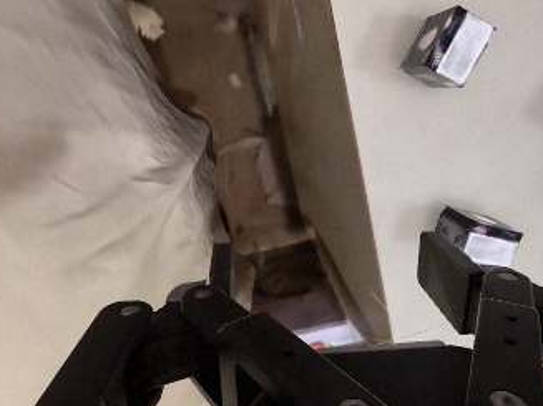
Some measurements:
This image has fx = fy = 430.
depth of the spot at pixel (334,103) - 47 cm
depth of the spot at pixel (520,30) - 41 cm
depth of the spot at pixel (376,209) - 44 cm
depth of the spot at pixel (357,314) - 62 cm
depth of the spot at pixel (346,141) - 46 cm
